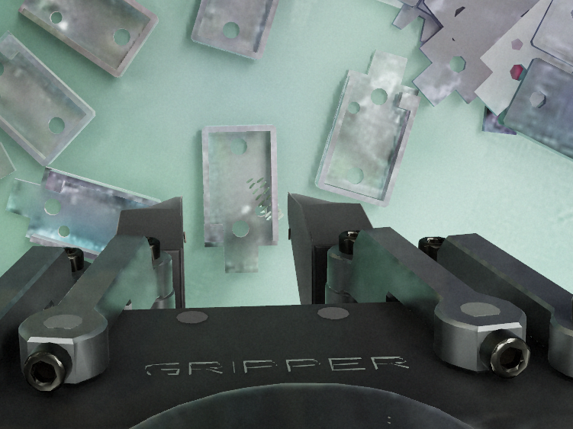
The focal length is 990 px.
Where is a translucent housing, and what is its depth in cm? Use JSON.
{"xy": [231, 188], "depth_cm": 25.3}
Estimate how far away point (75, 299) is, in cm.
13.1
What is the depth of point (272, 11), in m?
0.247
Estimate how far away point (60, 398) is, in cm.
11.7
